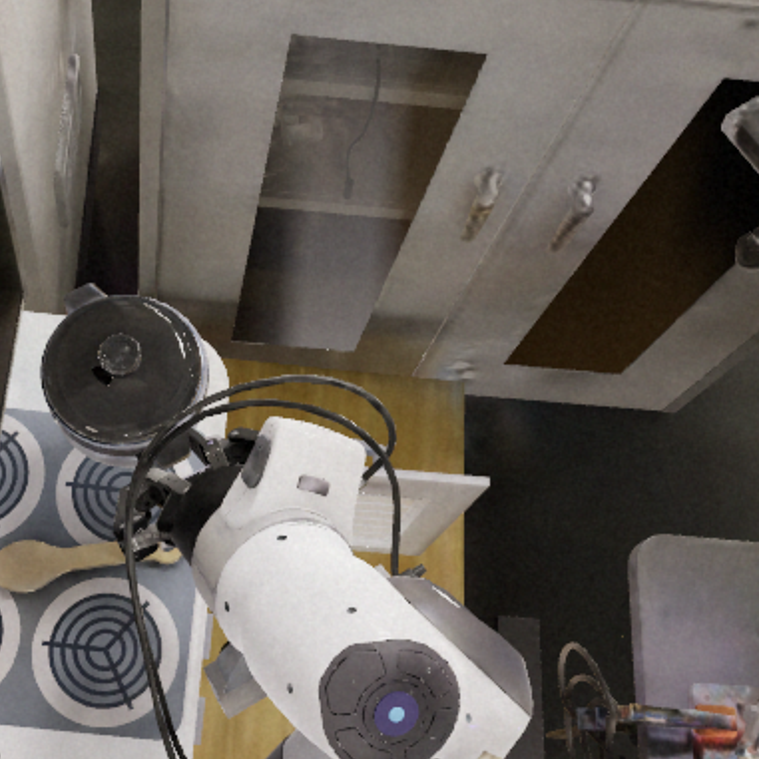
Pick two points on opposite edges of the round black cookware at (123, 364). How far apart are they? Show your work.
True size ≈ 12.0 cm
Endpoints: (57, 419), (182, 316)
Size in the image = √((182 − 57)² + (419 − 316)²) = 162 px
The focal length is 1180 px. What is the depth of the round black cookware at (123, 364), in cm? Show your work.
Depth = focal length × true size / size in the image = 1180 × 12.0 / 162 = 87.4 cm
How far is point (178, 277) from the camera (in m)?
1.628
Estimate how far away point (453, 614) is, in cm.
62.2
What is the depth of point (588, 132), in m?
1.253
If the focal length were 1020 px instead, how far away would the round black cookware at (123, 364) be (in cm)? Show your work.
Depth = focal length × true size / size in the image = 1020 × 12.0 / 162 = 75.6 cm
